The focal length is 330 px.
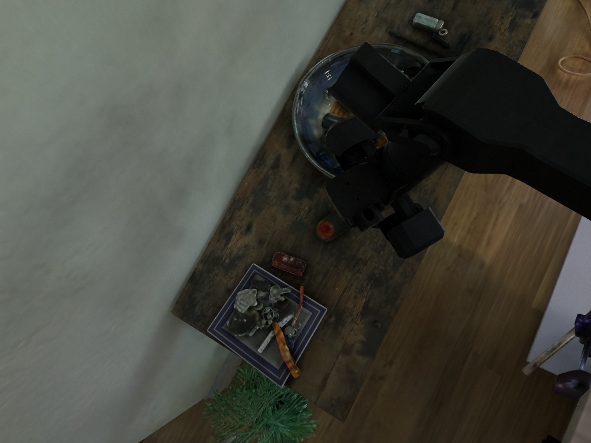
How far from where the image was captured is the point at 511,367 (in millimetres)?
1163

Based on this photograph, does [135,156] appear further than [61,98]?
Yes

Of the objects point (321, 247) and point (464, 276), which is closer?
point (321, 247)

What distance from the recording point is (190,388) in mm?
923

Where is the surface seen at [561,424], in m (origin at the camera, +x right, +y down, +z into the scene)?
(0.881, 0.671, 1.104)

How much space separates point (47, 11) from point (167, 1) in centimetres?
11.7

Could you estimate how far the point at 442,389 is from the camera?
117.9 centimetres

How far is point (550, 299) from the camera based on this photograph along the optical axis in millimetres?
1184

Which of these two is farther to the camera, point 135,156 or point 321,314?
point 321,314

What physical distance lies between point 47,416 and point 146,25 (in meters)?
0.49

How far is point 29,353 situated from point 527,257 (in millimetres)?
1443

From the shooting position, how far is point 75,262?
36.2 cm

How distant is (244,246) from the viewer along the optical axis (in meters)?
0.61

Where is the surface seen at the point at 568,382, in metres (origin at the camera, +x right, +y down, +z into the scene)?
(0.404, 0.237, 0.493)

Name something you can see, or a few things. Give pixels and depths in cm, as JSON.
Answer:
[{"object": "potted pine", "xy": [262, 392], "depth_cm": 80.7}, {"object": "hex key", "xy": [424, 47], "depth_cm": 64.6}, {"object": "pale grey-green block", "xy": [430, 26], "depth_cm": 64.2}]

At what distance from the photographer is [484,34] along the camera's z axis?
640mm

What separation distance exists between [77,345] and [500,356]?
1288 mm

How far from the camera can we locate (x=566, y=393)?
0.50 metres
